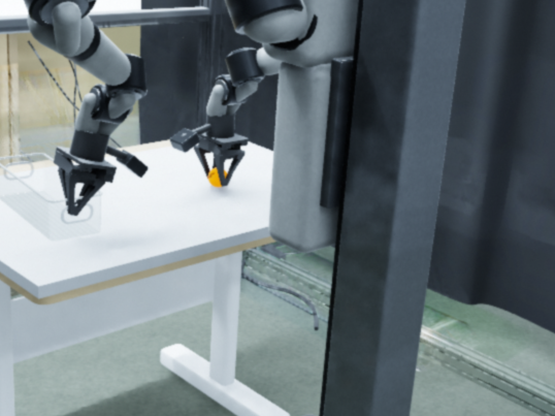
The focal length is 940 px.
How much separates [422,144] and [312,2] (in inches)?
9.60

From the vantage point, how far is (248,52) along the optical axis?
175.8 cm

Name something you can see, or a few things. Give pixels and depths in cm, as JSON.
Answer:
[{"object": "clear plastic bin", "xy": [42, 209], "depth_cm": 159.2}]

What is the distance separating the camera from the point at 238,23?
123.7 centimetres

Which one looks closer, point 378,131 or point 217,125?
point 378,131

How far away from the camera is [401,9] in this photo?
1217mm

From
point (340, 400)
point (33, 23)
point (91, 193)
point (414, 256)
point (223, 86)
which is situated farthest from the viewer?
point (223, 86)

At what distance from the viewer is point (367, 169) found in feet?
4.312

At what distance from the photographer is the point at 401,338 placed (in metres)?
1.397

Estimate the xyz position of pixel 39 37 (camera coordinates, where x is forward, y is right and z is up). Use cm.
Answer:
(127.6, -31.7, 22.7)

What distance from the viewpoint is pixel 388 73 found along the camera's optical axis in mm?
1254

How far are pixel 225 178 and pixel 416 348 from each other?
24.58 inches

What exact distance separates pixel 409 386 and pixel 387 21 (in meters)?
0.570

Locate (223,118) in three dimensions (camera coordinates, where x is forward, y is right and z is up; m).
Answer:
(1.839, -0.105, 0.175)

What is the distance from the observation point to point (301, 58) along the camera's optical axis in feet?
4.292

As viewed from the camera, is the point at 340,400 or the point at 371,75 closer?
the point at 371,75

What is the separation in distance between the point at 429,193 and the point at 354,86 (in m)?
0.187

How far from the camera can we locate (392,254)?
4.321 ft
